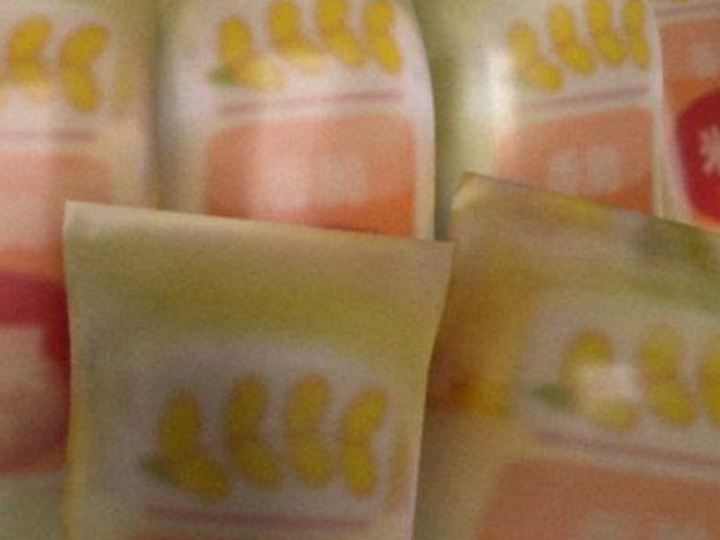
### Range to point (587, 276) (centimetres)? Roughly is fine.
11 centimeters or so.

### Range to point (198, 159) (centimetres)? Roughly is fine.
11 centimeters or so.

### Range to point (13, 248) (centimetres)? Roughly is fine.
10 centimeters or so.

